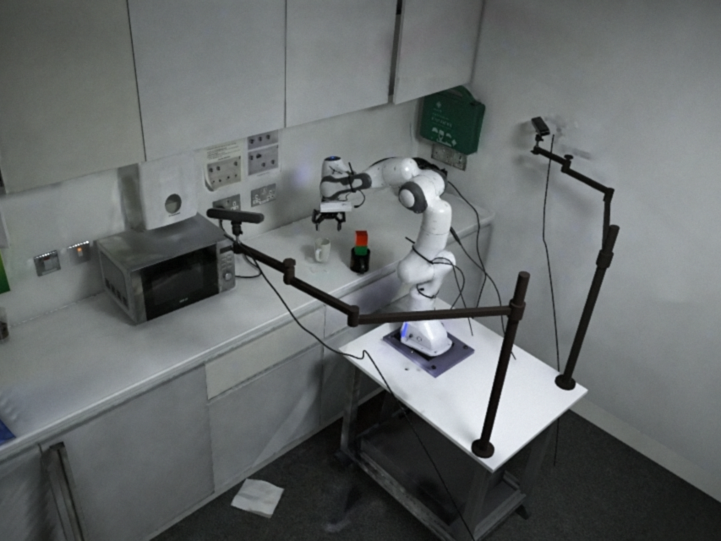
Which one is closer to the lens, the drawer at pixel 253,352 or the wall cupboard door at pixel 449,32, in this image? Reply in plain English.

Closer: the drawer

Which one is closer to the lens, the spot at 616,351 or the base cabinet door at pixel 275,397, in this image? Reply in plain English.

Closer: the base cabinet door at pixel 275,397

Which one is closer to the lens, the spot at 445,292 or the spot at 288,519, in this image? Reply in plain English.

Closer: the spot at 288,519

Which one is closer to the lens, the spot at 352,232 or the spot at 145,351, in this image? Reply in plain English.

Closer: the spot at 145,351

Quick sanity check: the spot at 653,411 more than 400 cm out from the camera? True or false?

false

Estimate the distance from the camera to the spot at 677,401. Reply in plain English.

That's 303 cm.

What is the Euclidean distance between the base cabinet door at pixel 275,397 and the drawer at pixel 253,352? Reply in plain English.

They're about 33 cm apart.

I'd like to know the distance between the wall cupboard door at pixel 449,32 and the spot at 445,292. Reply in plain English.

~130 cm

